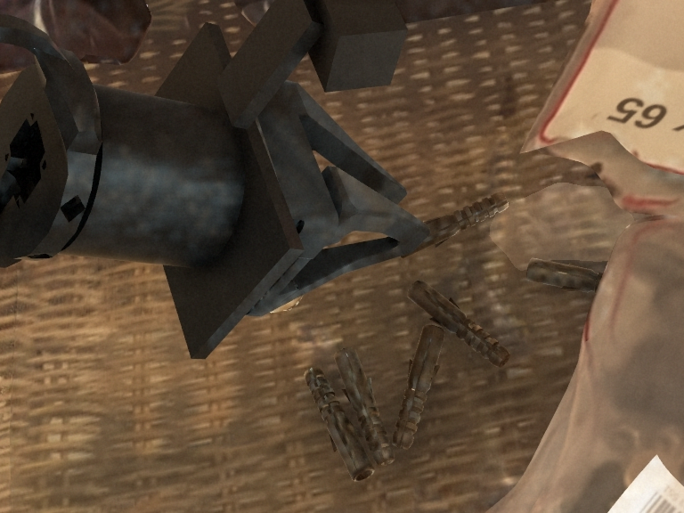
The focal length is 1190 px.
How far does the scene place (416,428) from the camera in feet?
1.596

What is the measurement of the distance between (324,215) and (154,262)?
6.0cm

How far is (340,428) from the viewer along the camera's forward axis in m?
0.491

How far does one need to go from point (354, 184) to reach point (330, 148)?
0.105 ft

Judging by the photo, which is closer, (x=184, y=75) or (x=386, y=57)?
(x=386, y=57)

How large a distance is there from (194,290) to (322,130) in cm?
7.7

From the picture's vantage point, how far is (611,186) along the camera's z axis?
502 millimetres

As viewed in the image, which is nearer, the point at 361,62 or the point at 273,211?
the point at 361,62

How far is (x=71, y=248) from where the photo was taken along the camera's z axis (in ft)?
1.245

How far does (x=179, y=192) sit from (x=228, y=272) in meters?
0.035

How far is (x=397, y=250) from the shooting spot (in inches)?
18.59

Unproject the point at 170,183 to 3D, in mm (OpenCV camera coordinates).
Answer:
(-55, -23, 382)

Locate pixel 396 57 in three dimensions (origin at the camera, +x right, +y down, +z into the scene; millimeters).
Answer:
(17, -61, 363)

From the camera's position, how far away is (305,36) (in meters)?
0.359

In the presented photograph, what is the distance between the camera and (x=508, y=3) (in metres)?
0.541

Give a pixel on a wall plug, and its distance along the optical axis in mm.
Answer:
(429, 297), 507 mm

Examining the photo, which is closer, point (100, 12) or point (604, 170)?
point (604, 170)

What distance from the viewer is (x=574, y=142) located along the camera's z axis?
0.510 metres
